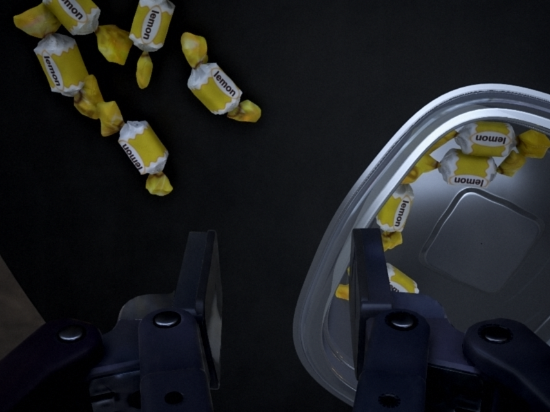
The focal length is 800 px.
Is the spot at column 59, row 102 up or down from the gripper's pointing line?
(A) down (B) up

A

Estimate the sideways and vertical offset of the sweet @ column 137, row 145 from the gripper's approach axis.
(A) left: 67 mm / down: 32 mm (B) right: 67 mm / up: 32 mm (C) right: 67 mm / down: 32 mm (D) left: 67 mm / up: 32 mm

A

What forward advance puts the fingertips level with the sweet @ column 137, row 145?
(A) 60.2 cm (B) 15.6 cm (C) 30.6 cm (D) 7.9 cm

B

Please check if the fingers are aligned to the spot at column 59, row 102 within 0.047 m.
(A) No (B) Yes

A

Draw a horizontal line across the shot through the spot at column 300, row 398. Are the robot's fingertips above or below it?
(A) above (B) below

A

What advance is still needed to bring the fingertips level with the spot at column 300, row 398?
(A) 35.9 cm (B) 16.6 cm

B

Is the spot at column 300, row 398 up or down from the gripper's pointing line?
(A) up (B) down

B

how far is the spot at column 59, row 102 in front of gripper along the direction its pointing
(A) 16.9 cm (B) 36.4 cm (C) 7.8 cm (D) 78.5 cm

A

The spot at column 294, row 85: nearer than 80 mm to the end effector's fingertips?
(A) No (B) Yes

A

